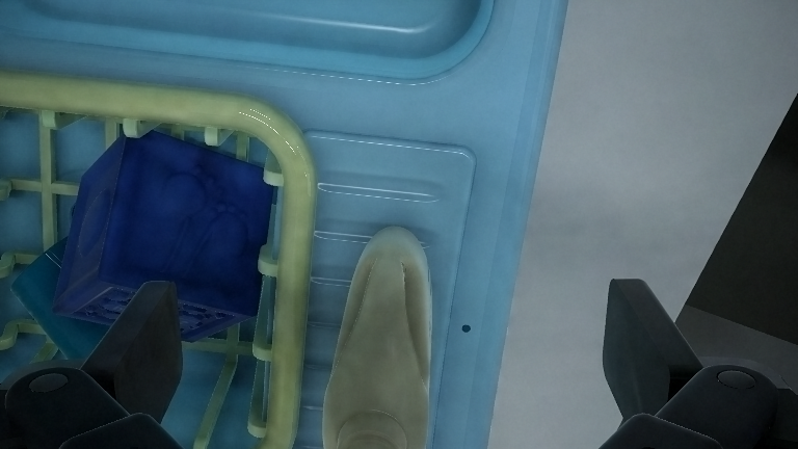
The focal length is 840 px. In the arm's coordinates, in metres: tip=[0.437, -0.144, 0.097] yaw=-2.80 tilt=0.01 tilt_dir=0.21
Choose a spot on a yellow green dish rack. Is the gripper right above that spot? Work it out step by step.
Yellow green dish rack: at (139, 104)
Going straight down, the gripper lands at: (398, 177)
Offset right in the image ≈ -0.077 m
Offset up in the image ≈ 0.024 m
Image right, in the arm's axes = (cos(yaw), sin(yaw)) = (cos(-2.80), sin(-2.80)) = (-0.942, -0.335)
Image up, in the arm's axes = (-sin(yaw), cos(yaw)) = (0.335, -0.942)
Move = offset right × image right + offset up × image up = -0.077 × (-0.942, -0.335) + 0.024 × (0.335, -0.942) = (0.081, 0.003) m
New position = tip + move = (0.437, -0.144) + (0.081, 0.003) = (0.518, -0.141) m
Length of the move = √(0.081² + 0.003²) = 0.081 m
Lined up (within 0.02 m)? 0.081 ≥ 0.02, so no
